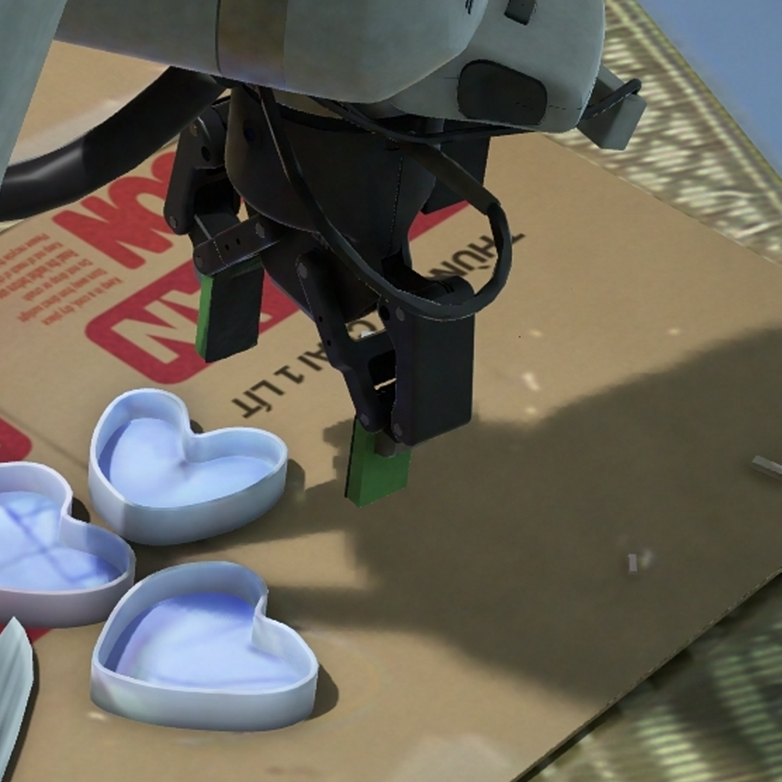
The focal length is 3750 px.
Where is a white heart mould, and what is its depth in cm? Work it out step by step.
Position in the image: (232, 484)
Edge pixels: (91, 443), (265, 512)
Apparent size = sqrt((265 - 91)**2 + (512 - 443)**2) = 187 px
Real size ~ 7.5 cm
Distance = focal length * real size / apparent size = 3750 * 7.5 / 187 = 150.4 cm
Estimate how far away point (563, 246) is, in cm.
165.8
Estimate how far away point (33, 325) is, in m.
1.58
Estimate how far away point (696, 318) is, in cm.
162.5
